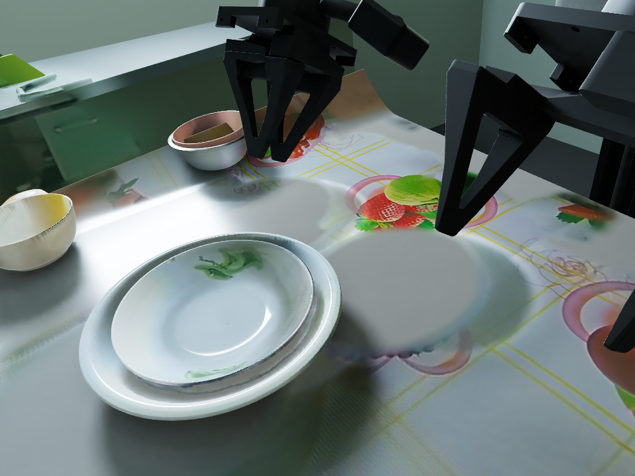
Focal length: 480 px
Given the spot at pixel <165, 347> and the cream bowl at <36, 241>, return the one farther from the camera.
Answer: cream bowl at <36, 241>
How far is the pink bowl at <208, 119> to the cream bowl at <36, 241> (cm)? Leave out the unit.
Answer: 31.0
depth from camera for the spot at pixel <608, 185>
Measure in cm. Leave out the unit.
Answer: 79.5
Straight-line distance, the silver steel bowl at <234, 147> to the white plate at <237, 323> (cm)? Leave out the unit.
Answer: 31.7
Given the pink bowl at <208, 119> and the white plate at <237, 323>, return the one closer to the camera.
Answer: white plate
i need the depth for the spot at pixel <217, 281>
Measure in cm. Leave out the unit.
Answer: 44.0
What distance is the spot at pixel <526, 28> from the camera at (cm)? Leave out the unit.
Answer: 20.4
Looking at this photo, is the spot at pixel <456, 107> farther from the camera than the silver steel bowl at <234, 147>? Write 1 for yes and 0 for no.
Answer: 0
